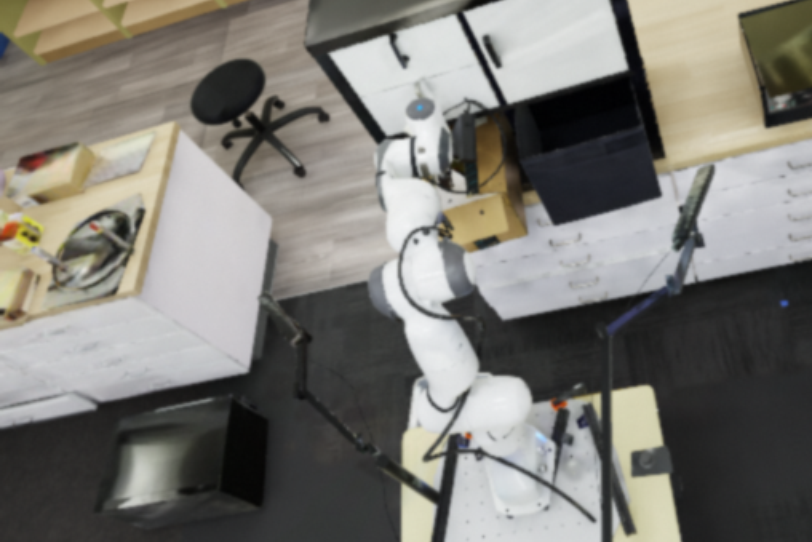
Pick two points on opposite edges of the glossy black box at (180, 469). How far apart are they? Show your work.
Actual size ≈ 46.4 cm
Opposite edges: (169, 406), (190, 521)
Size in the image = √((190 - 169)² + (521 - 406)²) = 117 px
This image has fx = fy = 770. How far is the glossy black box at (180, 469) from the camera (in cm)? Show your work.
Distance = focal length × actual size / size in the image = 770 × 46.4 / 117 = 305.4 cm
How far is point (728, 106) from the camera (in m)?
2.308
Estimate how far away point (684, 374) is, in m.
2.793
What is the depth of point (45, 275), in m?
2.864
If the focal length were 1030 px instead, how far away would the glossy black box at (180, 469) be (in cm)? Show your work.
Distance = focal length × actual size / size in the image = 1030 × 46.4 / 117 = 408.5 cm
